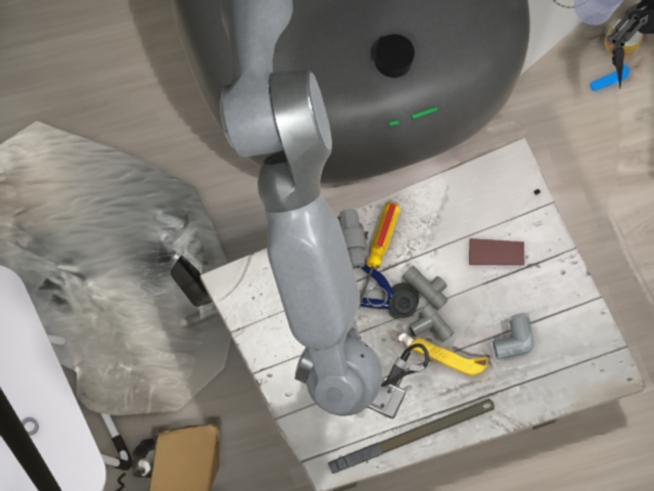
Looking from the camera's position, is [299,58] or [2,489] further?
[299,58]

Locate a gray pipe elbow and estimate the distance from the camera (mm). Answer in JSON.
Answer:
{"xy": [514, 344], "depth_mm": 2371}

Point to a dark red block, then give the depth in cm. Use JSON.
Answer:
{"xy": [484, 253], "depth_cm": 243.5}

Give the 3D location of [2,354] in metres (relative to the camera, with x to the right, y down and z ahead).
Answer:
(-0.479, 0.161, 2.358)

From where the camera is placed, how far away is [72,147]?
2.664 metres

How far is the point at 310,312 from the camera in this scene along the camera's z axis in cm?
192.1

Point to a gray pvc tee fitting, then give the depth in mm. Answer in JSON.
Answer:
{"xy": [415, 328], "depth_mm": 2377}

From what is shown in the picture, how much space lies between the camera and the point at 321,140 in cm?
183.9

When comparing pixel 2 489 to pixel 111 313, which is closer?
pixel 2 489

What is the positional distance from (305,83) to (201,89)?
2.627 feet

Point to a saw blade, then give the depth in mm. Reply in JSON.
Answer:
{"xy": [371, 452], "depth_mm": 2334}

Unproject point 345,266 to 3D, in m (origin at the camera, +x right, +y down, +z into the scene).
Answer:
(0.023, 0.026, 1.950)

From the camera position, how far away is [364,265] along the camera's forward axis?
240.4cm

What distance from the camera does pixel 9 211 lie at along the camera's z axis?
2625 millimetres

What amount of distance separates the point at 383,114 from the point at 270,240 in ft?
2.054

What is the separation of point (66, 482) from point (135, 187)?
1.814 feet

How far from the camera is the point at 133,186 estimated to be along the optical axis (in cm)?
264.0

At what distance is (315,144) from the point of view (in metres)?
1.839

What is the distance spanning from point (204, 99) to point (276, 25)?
730 millimetres

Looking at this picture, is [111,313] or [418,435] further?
[111,313]

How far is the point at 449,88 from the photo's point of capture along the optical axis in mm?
2492
